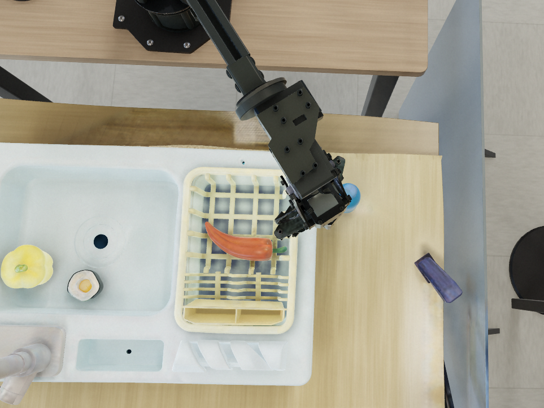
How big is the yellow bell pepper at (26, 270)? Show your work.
Physical size ≈ 4.8 cm
Endpoints: (26, 244), (26, 288)
Size in pixels = 288 − 244 = 44 px
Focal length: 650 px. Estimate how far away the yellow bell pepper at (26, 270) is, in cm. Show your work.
Depth = focal length × physical size ÷ size in pixels = 650 × 4.8 ÷ 44 = 70.9 cm
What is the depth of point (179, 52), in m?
0.898
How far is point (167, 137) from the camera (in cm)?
86.2
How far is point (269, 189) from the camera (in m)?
0.815
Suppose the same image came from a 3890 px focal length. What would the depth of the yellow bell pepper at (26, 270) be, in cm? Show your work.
Depth = focal length × physical size ÷ size in pixels = 3890 × 4.8 ÷ 44 = 424.4 cm
